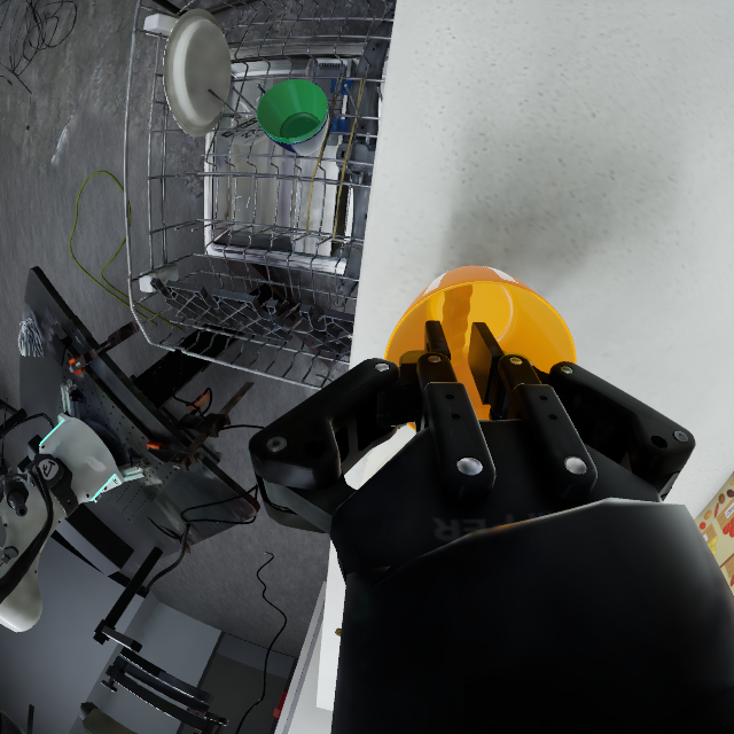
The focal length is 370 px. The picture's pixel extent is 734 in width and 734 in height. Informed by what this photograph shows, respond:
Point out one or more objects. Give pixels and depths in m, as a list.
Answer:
- dishwasher rack (359, 145): 0.417 m
- white plate (198, 33): 0.271 m

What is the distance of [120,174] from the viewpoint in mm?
1079

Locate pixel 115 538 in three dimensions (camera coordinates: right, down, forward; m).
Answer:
(-0.821, 0.559, 0.931)

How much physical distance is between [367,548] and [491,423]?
0.051m

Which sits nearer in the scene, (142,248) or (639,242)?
(639,242)

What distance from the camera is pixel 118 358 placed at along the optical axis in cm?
154.3

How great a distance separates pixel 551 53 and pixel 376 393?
193 mm

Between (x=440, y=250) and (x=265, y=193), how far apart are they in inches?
31.60

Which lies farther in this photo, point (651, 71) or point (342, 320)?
point (342, 320)

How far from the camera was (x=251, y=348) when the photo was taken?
1338 mm

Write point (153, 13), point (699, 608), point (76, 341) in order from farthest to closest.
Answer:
point (153, 13)
point (76, 341)
point (699, 608)

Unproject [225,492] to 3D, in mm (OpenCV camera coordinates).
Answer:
(-242, 215, 581)

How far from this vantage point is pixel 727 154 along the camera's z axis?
0.118 meters

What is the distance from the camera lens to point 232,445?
1.638m

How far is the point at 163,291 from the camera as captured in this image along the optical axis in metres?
0.434

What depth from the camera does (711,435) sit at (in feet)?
0.677

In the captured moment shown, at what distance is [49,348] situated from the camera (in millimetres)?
508
